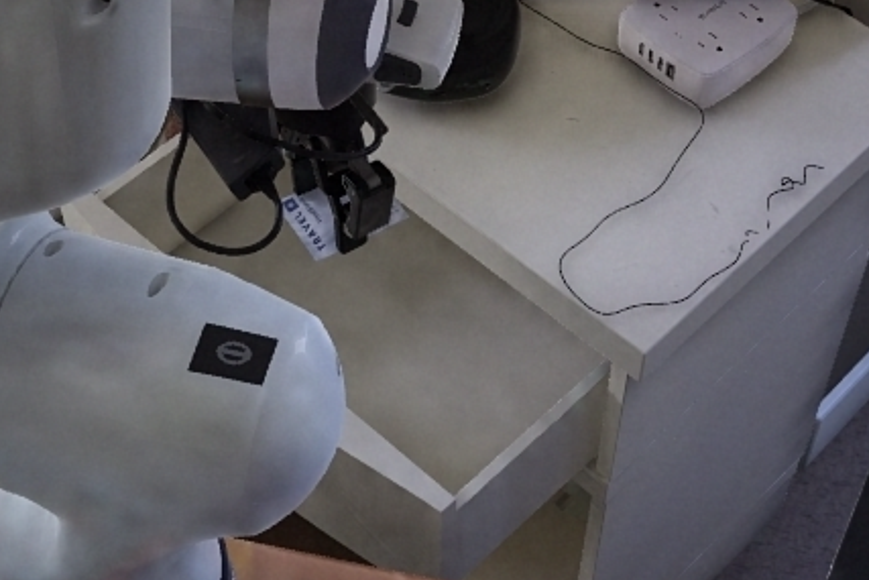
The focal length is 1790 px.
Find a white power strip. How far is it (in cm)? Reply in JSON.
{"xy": [715, 53], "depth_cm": 132.5}
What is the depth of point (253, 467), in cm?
67.7
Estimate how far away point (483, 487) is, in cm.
125.5
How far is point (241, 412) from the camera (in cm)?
67.3
